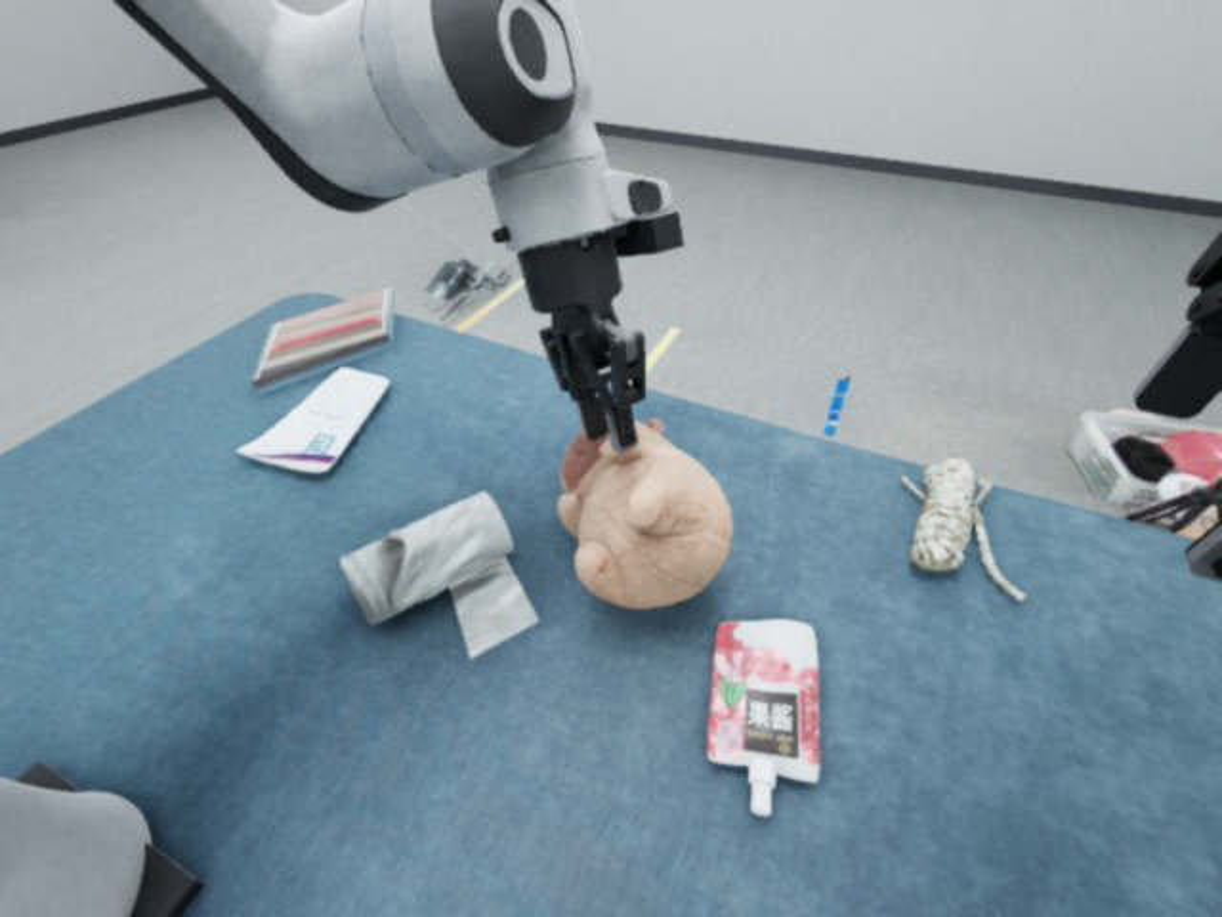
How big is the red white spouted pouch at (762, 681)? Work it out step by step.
Real size ≈ 13.4 cm
Edges: (762, 621), (762, 782)
Apparent size = 782 - 621 = 161 px
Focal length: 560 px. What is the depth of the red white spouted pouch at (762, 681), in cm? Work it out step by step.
Distance = focal length · real size / apparent size = 560 · 13.4 / 161 = 46.6 cm
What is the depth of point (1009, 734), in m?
0.443
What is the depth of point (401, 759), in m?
0.427
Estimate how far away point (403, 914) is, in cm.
36.1
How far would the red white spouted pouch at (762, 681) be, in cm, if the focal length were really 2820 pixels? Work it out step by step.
Distance = focal length · real size / apparent size = 2820 · 13.4 / 161 = 234.7 cm
